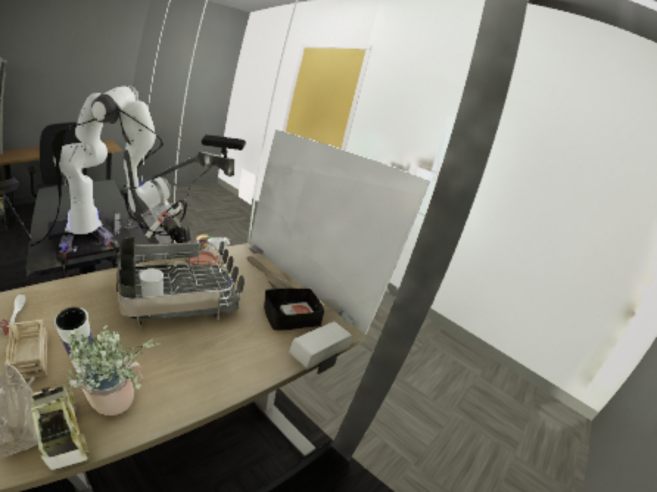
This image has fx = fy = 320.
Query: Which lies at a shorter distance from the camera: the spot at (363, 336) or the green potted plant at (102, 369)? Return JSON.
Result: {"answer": "green potted plant at (102, 369)"}
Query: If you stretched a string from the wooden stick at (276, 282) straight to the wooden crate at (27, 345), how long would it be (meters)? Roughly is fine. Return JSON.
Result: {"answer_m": 0.91}
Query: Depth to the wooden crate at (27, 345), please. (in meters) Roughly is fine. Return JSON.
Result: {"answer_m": 0.56}
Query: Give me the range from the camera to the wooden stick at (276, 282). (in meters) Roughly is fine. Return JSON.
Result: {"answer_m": 1.20}
